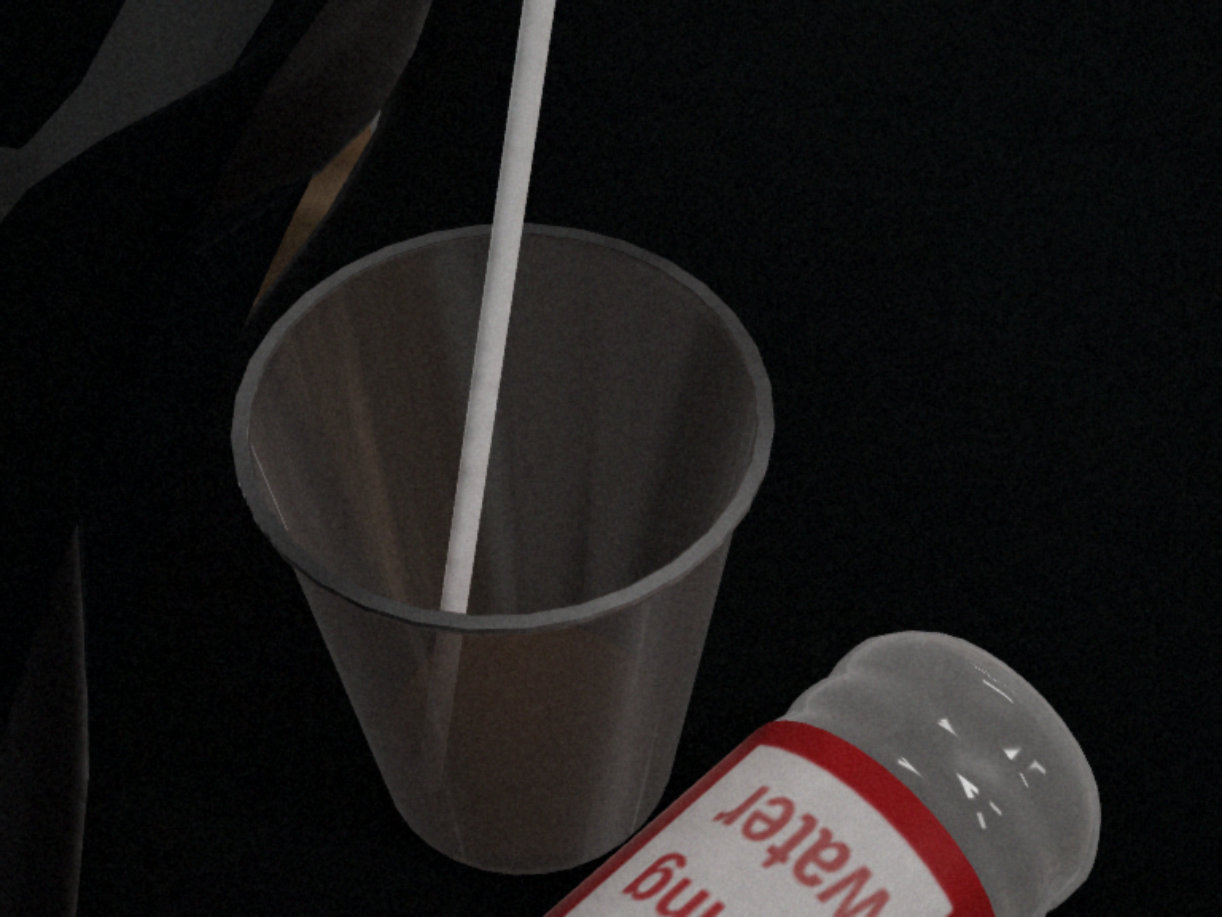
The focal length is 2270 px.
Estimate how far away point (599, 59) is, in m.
0.622
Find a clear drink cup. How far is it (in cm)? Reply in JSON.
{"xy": [587, 484], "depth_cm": 46.1}
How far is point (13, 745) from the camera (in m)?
0.420
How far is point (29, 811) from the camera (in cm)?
41.7
